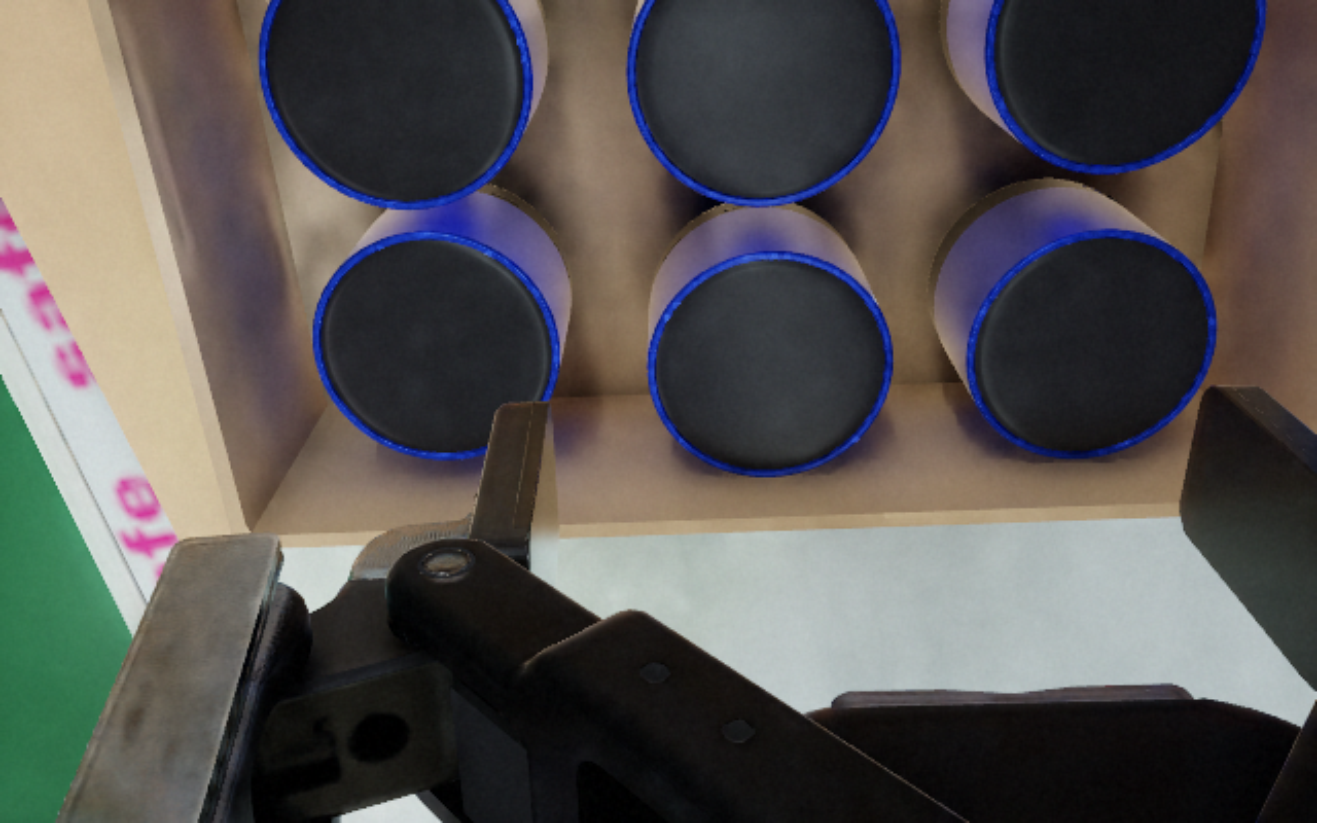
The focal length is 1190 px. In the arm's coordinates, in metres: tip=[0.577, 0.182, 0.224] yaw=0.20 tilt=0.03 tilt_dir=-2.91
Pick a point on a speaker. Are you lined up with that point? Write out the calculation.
Speaker: pixel (787, 348)
Going straight down, the gripper lands at: (766, 155)
Gap right in the picture: about 0.001 m
Gap up in the picture: about -0.034 m
Picture right, in the arm's axes = (cos(yaw), sin(yaw)) = (cos(0.20), sin(0.20)) = (0.980, 0.199)
Picture up, in the arm's axes = (-sin(yaw), cos(yaw)) = (-0.199, 0.980)
Move = gap right * picture right + gap up * picture up = 0.001 * (0.980, 0.199) + (-0.034) * (-0.199, 0.980) = (0.008, -0.033) m
New position = tip + move = (0.577, 0.182) + (0.008, -0.033) = (0.585, 0.149) m
Length of the move = sqrt(0.008^2 + (-0.033)^2) = 0.034 m
Lined up (within 0.02 m)? 0.034 >= 0.02, so no
